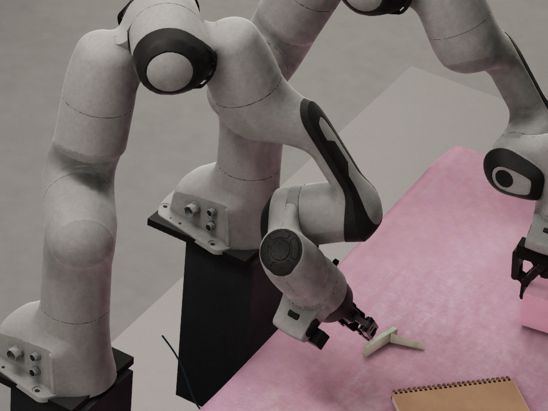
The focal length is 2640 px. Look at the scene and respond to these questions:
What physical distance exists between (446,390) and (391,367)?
0.107 metres

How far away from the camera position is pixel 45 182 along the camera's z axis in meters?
4.049

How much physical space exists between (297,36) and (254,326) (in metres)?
0.594

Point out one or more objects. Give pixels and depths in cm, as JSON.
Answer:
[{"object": "pale green bar", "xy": [369, 350], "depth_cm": 434.0}]

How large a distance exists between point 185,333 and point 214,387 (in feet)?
0.368

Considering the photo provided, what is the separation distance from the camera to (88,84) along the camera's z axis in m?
3.879

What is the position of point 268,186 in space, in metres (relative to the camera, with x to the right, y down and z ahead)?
(-0.010, -0.033, 4.498)

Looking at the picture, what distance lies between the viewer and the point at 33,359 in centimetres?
416.5

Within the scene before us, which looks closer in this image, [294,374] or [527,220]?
[294,374]

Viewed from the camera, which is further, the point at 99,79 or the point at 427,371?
the point at 427,371

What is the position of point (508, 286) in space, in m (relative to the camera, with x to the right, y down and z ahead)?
(0.403, 0.139, 4.532)

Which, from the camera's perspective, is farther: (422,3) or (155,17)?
(422,3)

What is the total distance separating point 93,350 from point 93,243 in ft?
0.908

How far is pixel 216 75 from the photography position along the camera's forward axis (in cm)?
388.5

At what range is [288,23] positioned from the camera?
427.3 cm

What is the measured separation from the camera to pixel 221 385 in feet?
15.457

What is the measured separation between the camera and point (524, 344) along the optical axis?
440.3cm

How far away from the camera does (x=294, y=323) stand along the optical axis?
411.5 centimetres
